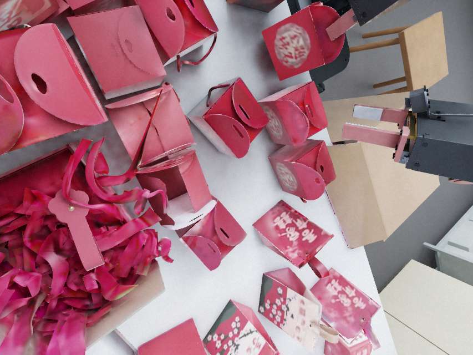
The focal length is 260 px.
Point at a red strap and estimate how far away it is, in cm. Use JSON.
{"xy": [87, 249], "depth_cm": 28.3}
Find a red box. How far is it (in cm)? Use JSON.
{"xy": [43, 106], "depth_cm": 22.1}
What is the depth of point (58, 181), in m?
0.298
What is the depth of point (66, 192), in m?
0.277
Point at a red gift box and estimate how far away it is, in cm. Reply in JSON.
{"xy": [234, 116], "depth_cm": 42.1}
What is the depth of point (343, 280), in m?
0.688
